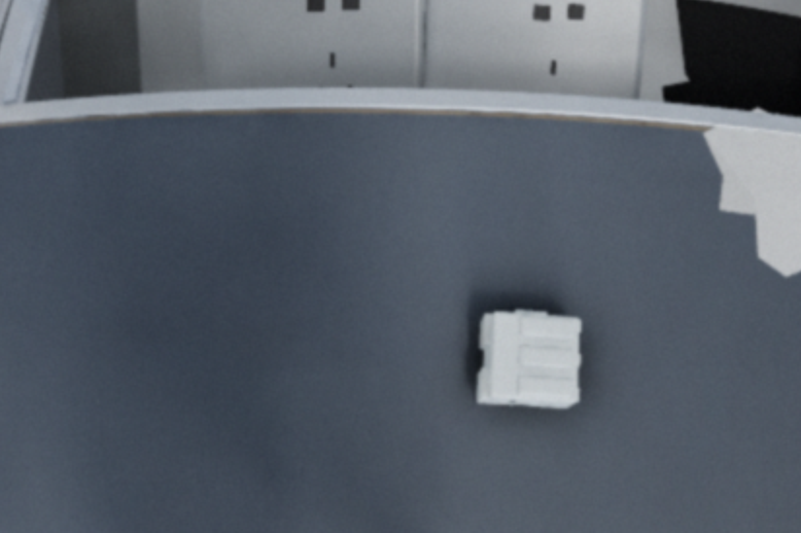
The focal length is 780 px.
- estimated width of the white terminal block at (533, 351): 0.025 m.
